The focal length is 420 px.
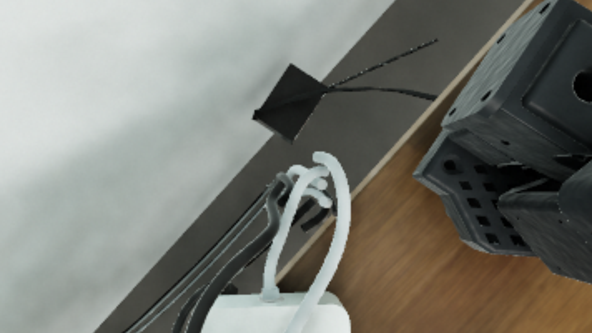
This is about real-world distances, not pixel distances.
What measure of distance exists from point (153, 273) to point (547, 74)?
94.5 centimetres

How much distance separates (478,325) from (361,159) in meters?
0.772

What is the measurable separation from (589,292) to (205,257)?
818mm

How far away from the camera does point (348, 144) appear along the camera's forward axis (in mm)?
995

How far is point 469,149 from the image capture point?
0.196 metres

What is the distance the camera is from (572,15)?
0.150 metres

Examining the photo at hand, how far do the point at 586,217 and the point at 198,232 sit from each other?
898 mm

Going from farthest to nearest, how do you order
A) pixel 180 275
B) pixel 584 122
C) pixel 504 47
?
pixel 180 275, pixel 504 47, pixel 584 122

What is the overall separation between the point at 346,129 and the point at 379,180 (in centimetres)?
77.3

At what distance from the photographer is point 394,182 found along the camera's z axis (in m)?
0.233

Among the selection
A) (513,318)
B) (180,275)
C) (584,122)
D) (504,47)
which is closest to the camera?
(584,122)

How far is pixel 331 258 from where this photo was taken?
0.189 meters

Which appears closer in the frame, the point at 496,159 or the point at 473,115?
the point at 473,115

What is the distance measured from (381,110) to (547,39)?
34.16 inches

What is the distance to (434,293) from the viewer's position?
0.755 ft

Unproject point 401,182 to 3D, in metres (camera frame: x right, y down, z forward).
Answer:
(0.056, 0.009, 0.233)

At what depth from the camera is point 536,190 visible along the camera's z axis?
0.601 feet

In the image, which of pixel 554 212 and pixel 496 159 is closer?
pixel 554 212

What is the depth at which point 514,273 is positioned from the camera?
0.233 metres

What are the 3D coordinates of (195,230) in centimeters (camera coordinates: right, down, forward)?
(-24.0, 15.2, 95.8)

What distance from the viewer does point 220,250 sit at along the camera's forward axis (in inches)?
37.72

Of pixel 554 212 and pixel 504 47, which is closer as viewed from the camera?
pixel 554 212

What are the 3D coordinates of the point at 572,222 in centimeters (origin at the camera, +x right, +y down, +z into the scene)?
(8.5, 1.8, 13.7)
